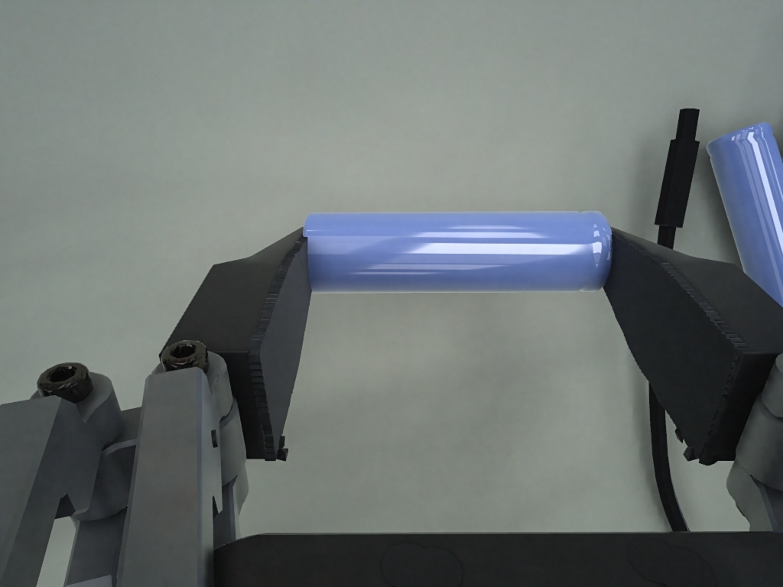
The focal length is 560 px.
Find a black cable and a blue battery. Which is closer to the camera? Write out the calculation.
Black cable: at (676, 168), depth ≈ 16.5 cm
Blue battery: at (435, 247), depth ≈ 11.7 cm
Depths: 11.7 < 16.5
Answer: blue battery
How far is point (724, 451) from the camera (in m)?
0.083
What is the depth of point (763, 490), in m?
0.074
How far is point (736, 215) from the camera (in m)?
0.176
